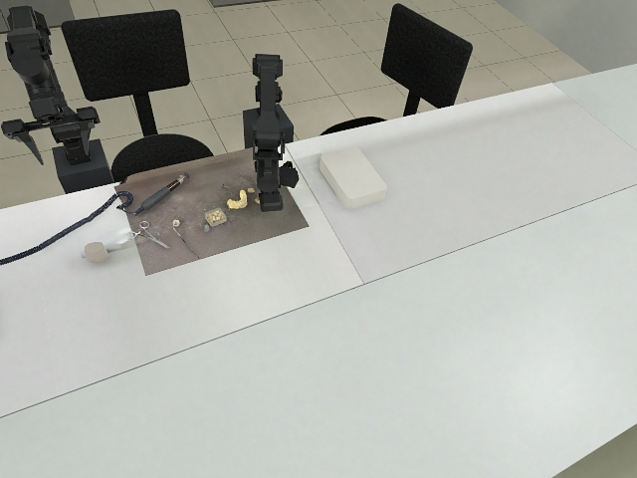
Prompt: Range to the dark coiled handpiece cord at (48, 243)? Give it in centimetres. Spell it out.
Response: one hundred twenty-nine centimetres

Prompt: Tell me the distance from the viewpoint to the spot at (565, 236). Give it in centimetres. Spell it out.
Response: one hundred forty-six centimetres

Prompt: How far away from the viewer does the gray rotary handpiece at (160, 196) sit? Give it in centimetres. Spell it out.
Response: one hundred forty-one centimetres

Prompt: What is the distance between the camera and the spot at (72, 152)? Give it in centimetres. Spell it out.
Response: one hundred forty-six centimetres

Prompt: How far is the spot at (204, 386) from where the picture was taken? Give it in centimetres. Spell it out.
Response: one hundred nine centimetres

Prompt: What is the distance between the camera and the spot at (176, 197)? Give it in centimetres. Spell it out.
Response: one hundred forty-four centimetres

Prompt: For this image, determine the depth of the spot at (571, 440). Give it in centimetres. Spell it out.
Response: one hundred six centimetres

